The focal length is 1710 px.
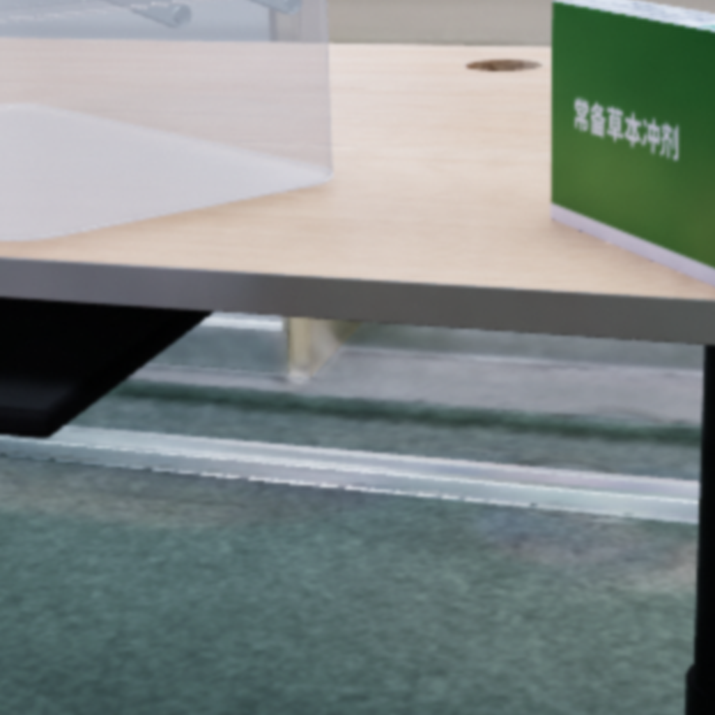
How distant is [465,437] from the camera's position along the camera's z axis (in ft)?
6.964

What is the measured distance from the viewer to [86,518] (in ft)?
6.302

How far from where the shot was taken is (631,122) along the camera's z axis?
24.91 inches

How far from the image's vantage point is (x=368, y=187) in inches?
30.14

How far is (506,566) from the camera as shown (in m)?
1.779

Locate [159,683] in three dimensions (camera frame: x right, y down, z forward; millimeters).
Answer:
(-180, 296, 1569)

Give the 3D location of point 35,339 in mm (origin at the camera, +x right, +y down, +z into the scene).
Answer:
(-144, -8, 761)

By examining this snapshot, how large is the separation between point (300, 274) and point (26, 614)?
3.785ft

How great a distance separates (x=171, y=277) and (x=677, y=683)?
1.023 metres

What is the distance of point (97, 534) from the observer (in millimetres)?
1879

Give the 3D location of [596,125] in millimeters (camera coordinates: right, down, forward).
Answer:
(92, -90, 656)

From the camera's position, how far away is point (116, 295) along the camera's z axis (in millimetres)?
653

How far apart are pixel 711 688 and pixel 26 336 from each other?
42.0 cm

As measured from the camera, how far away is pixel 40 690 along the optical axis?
1.562 m

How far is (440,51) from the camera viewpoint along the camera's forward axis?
3.824ft
